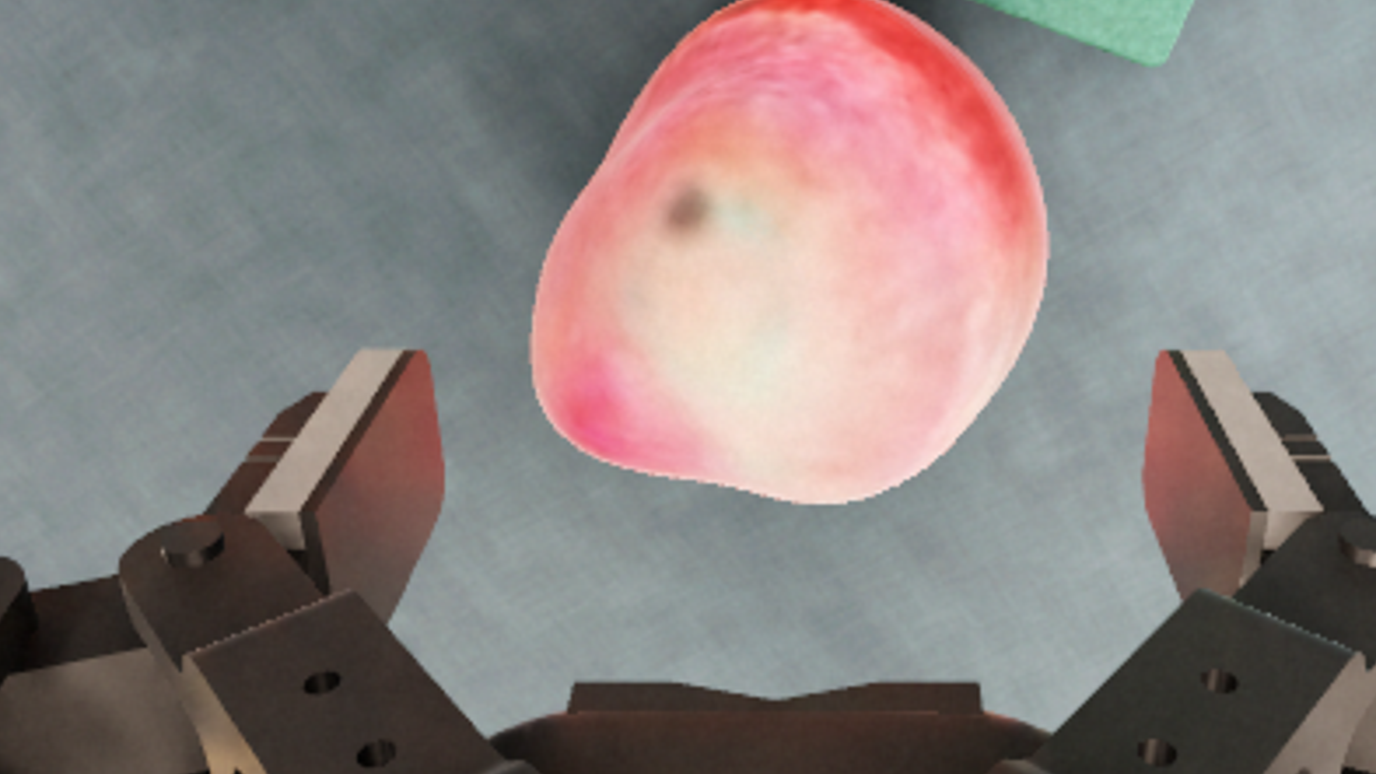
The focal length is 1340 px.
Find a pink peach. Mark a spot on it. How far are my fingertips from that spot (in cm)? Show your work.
Where the fingertips would meet: pixel (794, 396), depth ≈ 16.5 cm
Pink peach: pixel (824, 211), depth ≈ 17.5 cm
Forward = object depth − fingertip depth = 17.5 − 16.5 = 1.0 cm
Right of the fingertips ≈ 0.4 cm
Down from the fingertips ≈ -2.4 cm
Distance = √(forward² + right² + down²) = √(1.0² + 0.4² + (-2.4)²) = 2.6 cm
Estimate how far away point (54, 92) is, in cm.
24.1
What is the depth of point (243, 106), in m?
0.242
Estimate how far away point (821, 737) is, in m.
0.095
